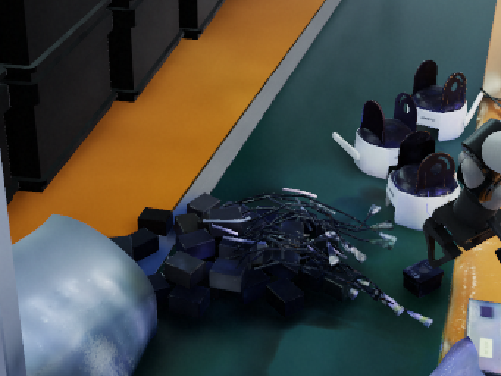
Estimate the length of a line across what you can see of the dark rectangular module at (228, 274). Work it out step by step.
Actual size ≈ 5.9 cm
Opposite edges: (208, 271), (247, 278)
Size in pixels = sqrt((247 - 208)^2 + (278 - 271)^2) = 40 px
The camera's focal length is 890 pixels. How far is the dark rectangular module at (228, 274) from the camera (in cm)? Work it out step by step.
Distance = focal length * actual size / size in pixels = 890 * 5.9 / 40 = 131.3 cm
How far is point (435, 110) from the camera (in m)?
1.825
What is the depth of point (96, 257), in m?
1.231
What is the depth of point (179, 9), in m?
2.293
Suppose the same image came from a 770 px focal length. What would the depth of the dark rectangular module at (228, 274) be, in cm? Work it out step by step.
Distance = focal length * actual size / size in pixels = 770 * 5.9 / 40 = 113.6 cm
